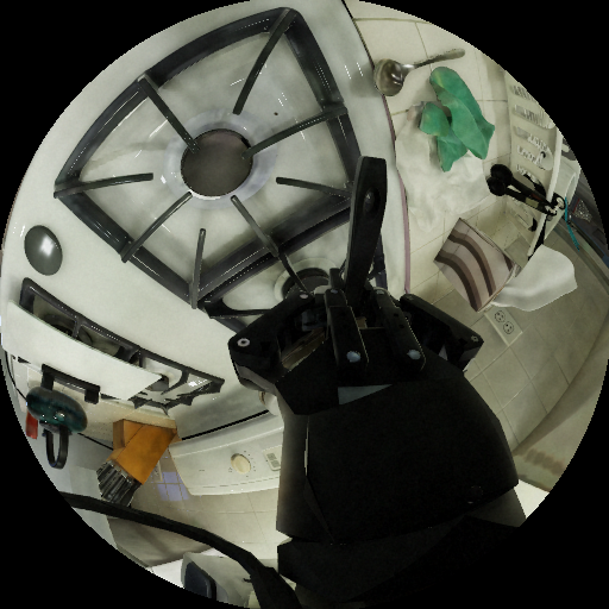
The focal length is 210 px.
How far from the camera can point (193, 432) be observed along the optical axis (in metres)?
0.482

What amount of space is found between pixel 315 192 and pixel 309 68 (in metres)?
0.146

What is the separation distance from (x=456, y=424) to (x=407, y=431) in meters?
0.012

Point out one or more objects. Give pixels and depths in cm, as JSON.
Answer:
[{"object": "green cloth", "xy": [460, 126], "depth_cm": 11.7}, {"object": "knife block", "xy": [129, 453], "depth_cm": 36.8}, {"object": "burner grate", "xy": [324, 92], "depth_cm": 11.7}, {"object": "striped box", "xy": [465, 249], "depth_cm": 28.0}, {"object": "white cutting board", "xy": [115, 376], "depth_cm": 25.0}]

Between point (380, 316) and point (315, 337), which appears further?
point (315, 337)

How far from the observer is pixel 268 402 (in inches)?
6.31

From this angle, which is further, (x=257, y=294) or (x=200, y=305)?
(x=257, y=294)

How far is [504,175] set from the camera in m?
0.202

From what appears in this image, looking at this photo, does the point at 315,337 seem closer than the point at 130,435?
Yes

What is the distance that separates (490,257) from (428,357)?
0.302 m

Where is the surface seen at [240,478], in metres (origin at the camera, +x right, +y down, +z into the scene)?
(-0.145, 0.397, 0.356)

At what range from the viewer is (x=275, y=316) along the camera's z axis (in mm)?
104

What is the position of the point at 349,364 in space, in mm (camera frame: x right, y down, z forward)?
(16, 21, 72)

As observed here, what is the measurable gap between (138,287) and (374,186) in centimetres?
26.2

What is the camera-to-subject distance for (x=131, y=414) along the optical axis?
420mm

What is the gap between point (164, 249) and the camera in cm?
19.9

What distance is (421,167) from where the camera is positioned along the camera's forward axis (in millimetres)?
194

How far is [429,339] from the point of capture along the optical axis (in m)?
0.109
